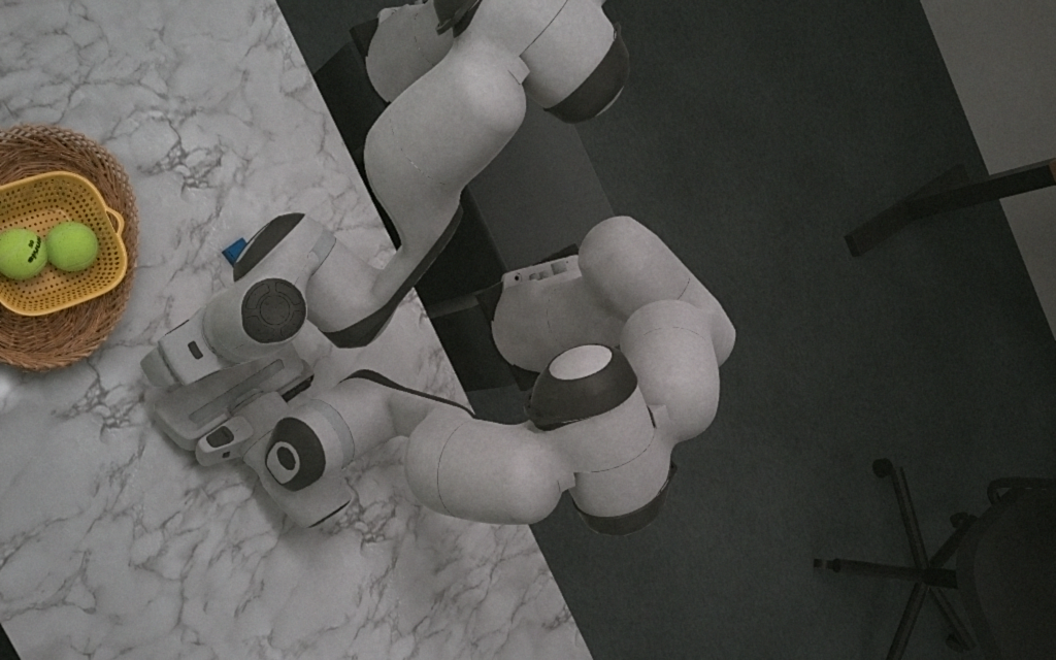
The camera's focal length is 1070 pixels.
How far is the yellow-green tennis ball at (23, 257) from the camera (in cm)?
129.6
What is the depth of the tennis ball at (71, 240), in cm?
130.5
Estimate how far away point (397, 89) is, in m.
1.590
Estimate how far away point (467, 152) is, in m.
1.025
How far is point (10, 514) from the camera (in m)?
1.310
